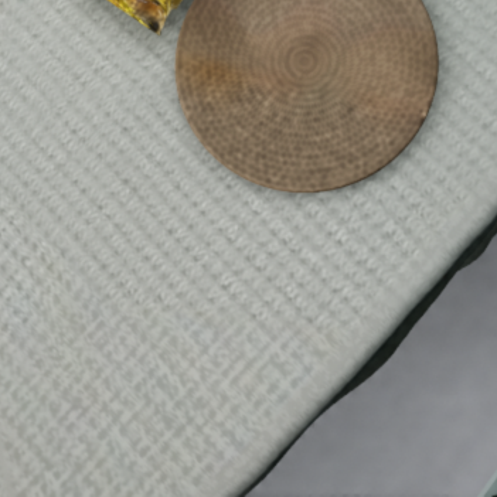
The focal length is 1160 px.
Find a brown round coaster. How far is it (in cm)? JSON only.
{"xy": [349, 57], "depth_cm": 71.9}
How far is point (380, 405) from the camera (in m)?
1.384
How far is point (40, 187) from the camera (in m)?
0.737
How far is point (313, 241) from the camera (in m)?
0.709
